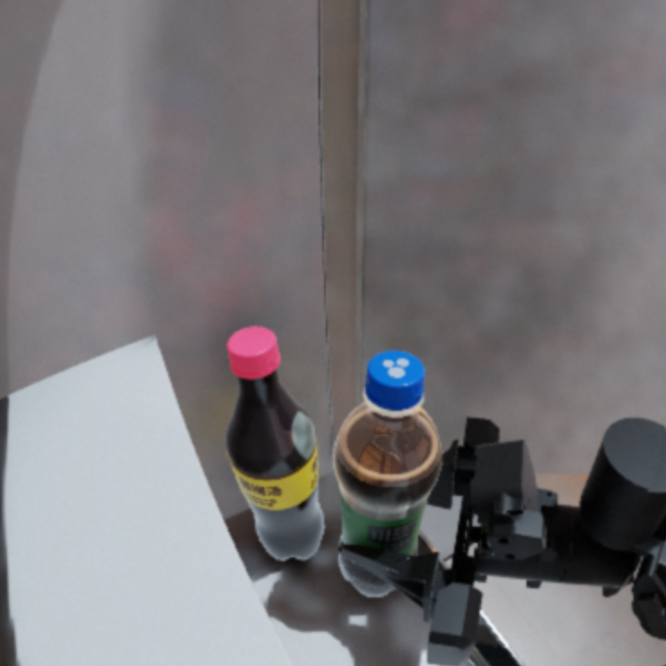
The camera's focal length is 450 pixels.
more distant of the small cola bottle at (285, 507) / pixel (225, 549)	The small cola bottle at (285, 507)
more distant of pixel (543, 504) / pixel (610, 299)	Pixel (610, 299)
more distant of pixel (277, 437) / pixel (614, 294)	Pixel (614, 294)
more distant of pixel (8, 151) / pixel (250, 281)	Pixel (250, 281)
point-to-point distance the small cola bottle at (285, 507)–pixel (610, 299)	321mm
